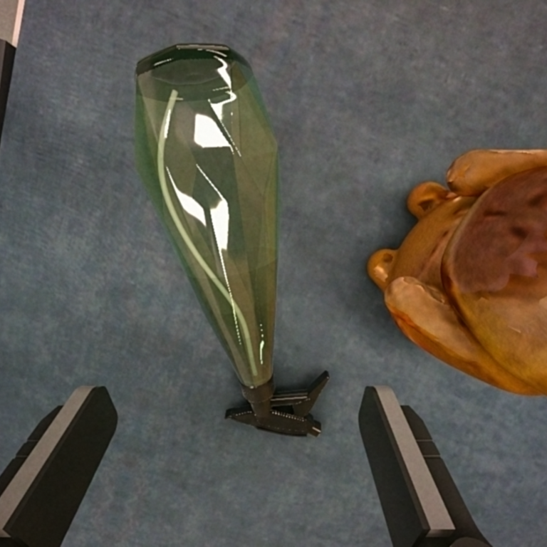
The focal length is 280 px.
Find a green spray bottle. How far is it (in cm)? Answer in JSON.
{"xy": [206, 178], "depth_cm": 15.6}
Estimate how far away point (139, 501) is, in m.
0.305
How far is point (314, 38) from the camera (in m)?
0.225
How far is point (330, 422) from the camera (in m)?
0.281
